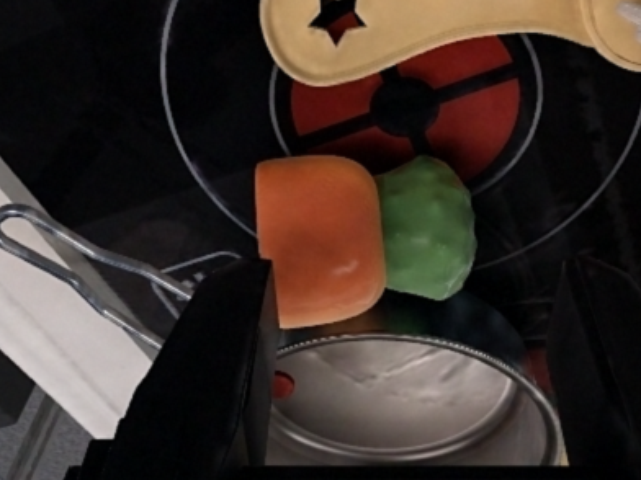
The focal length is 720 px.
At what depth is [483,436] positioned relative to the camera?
0.755ft

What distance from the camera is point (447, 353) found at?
20.9 cm

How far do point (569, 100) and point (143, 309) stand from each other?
129 millimetres

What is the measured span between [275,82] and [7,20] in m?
0.06

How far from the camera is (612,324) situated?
11.2cm

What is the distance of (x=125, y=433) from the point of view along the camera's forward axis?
3.86 inches

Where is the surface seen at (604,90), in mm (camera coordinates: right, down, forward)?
(62, -33, 153)

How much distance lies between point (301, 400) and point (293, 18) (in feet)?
0.42

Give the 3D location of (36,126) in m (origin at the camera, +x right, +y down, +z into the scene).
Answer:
(-0.066, -0.027, 0.172)

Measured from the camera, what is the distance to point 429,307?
0.18m

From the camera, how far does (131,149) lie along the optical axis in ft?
0.57

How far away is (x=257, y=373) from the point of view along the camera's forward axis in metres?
0.12

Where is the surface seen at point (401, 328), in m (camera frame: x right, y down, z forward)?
(0.020, 0.021, 0.171)

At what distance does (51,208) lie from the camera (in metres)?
0.19

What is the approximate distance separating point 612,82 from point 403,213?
0.179 ft

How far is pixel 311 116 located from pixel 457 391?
4.06 inches

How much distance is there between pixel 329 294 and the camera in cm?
14.7
